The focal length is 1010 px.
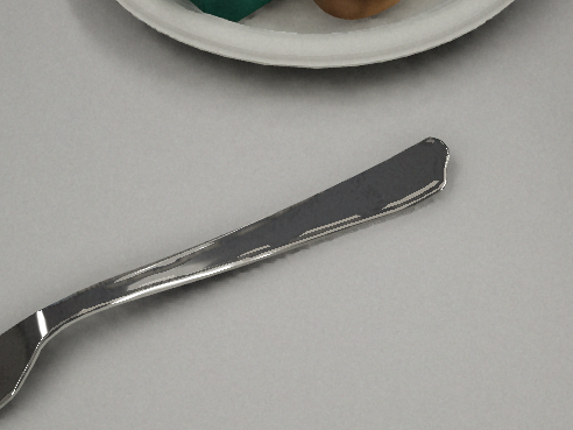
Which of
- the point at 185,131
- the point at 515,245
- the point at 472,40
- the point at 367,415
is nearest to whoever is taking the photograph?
the point at 367,415

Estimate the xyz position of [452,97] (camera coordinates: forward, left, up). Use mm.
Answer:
(293, -48, 34)

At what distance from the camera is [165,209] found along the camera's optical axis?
0.27m

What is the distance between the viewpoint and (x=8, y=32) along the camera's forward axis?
1.019 feet

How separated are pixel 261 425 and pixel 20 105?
0.12 m

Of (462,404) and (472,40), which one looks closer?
(462,404)

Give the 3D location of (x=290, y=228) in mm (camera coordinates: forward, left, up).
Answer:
(261, -1, -4)

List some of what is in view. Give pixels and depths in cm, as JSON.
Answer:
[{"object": "silver fork", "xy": [363, 199], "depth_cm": 26.8}]

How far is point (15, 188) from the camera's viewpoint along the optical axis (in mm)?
275

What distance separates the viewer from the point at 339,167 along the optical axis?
0.912 feet

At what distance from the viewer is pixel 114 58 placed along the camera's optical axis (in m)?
0.30

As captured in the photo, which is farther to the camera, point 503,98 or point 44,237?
point 503,98

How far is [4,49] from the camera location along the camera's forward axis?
306 mm

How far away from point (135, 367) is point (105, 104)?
0.09 meters

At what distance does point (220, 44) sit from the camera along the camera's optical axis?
284mm

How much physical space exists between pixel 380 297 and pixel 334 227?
2.3 cm

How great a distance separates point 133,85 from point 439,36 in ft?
0.29

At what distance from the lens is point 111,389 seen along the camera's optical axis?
0.24 m
